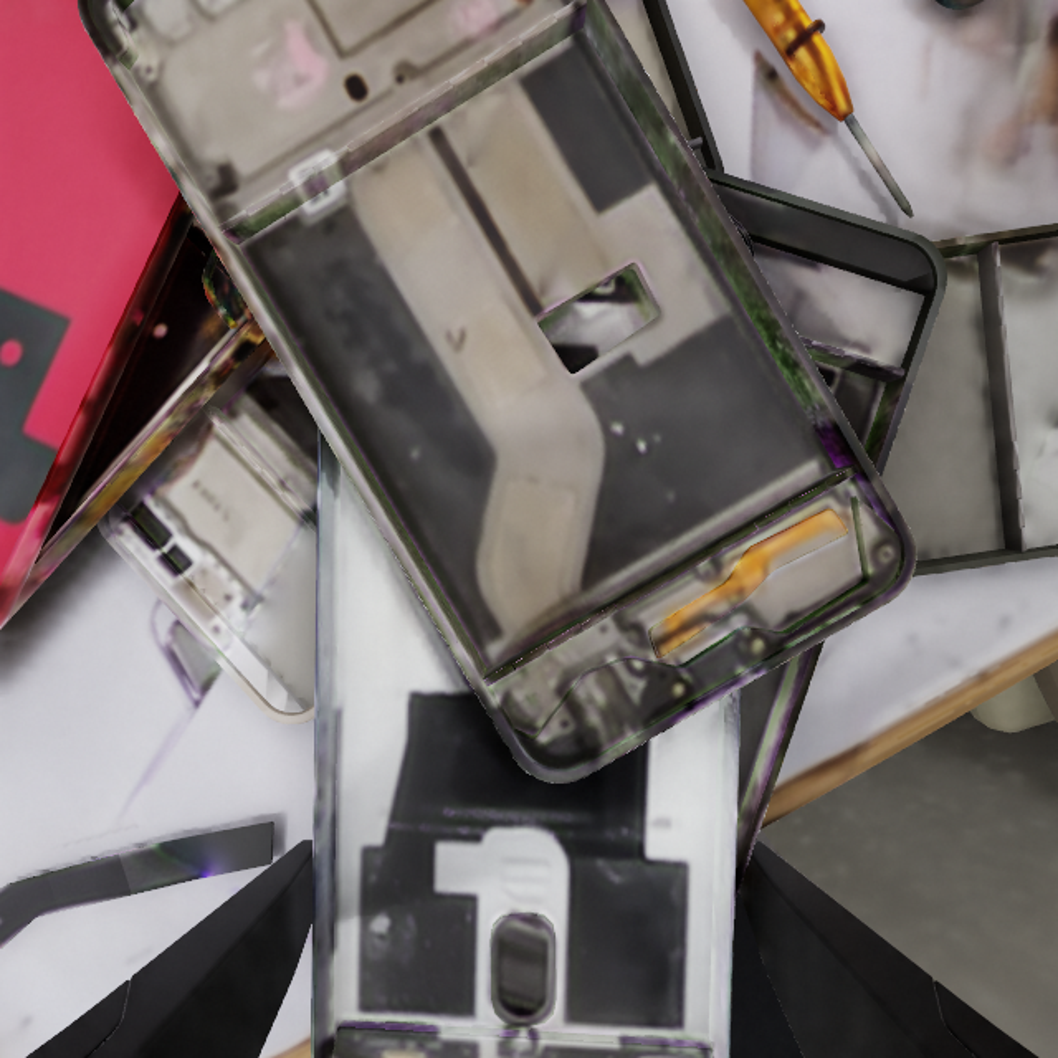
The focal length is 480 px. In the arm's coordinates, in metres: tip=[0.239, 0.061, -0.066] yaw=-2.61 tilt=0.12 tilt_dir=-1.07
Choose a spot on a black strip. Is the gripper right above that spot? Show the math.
Black strip: at (252, 852)
Going straight down, the gripper lands at: (530, 816)
Error right in the image ≈ -0.066 m
Error up in the image ≈ -0.006 m
Image right, in the arm's axes = (cos(yaw), sin(yaw)) = (cos(-2.61), sin(-2.61)) = (-0.862, -0.507)
Image up, in the arm's axes = (-sin(yaw), cos(yaw)) = (0.507, -0.862)
Move = error right × image right + error up × image up = -0.066 × (-0.862, -0.507) + (-0.006) × (0.507, -0.862) = (0.054, 0.039) m
Target = tip + move = (0.239, 0.061) + (0.054, 0.039) = (0.293, 0.100) m
Length of the move = √(0.054² + 0.039²) = 0.067 m
Lined up (within 0.02 m)? 0.067 ≥ 0.02, so no
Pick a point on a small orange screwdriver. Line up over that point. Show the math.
Small orange screwdriver: at (814, 57)
Going straight down, the gripper lands at: (530, 816)
Error right in the image ≈ 0.063 m
Error up in the image ≈ 0.174 m
Image right, in the arm's axes = (cos(yaw), sin(yaw)) = (cos(-2.61), sin(-2.61)) = (-0.862, -0.507)
Image up, in the arm's axes = (-sin(yaw), cos(yaw)) = (0.507, -0.862)
Move = error right × image right + error up × image up = 0.063 × (-0.862, -0.507) + 0.174 × (0.507, -0.862) = (0.034, -0.182) m
Target = tip + move = (0.239, 0.061) + (0.034, -0.182) = (0.273, -0.121) m
Length of the move = √(0.034² + (-0.182)²) = 0.185 m
Lined up to begin with (within 0.02 m)? 0.185 ≥ 0.02, so no
